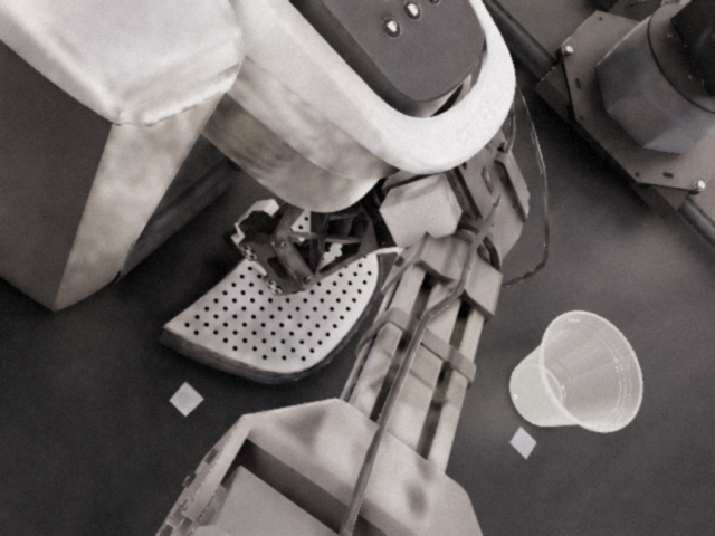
The estimated depth of the clear plastic cup seen at x=591, y=357 from the camera is 670 mm.
Taking depth into account, the surface at x=294, y=240 and the perforated drip tray seen at x=246, y=351 are 84 mm apart.
Between the perforated drip tray seen at x=246, y=351 and the surface at x=685, y=305, the lens is nearest to the perforated drip tray seen at x=246, y=351.
The distance between the lens and the surface at x=294, y=240 is 544 mm.
The surface at x=31, y=468 has a depth from the camera of 506 mm.
